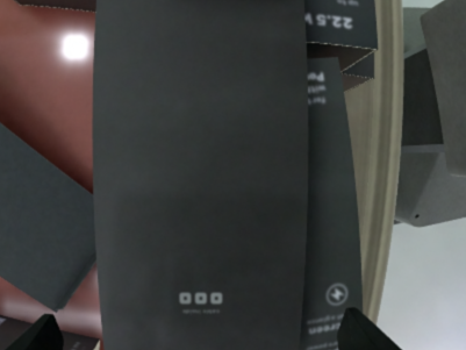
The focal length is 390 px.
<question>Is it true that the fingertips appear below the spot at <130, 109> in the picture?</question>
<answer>Yes.</answer>
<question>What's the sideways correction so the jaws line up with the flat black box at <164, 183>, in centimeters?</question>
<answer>left by 1.4</answer>
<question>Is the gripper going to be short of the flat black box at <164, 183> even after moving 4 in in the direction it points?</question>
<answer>No.</answer>
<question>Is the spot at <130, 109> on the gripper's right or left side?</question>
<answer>left</answer>
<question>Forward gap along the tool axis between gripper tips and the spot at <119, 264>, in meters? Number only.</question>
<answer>0.042</answer>
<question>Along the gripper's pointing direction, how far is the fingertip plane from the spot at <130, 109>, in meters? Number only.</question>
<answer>0.071</answer>
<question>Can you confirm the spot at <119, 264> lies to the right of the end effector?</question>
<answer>No.</answer>
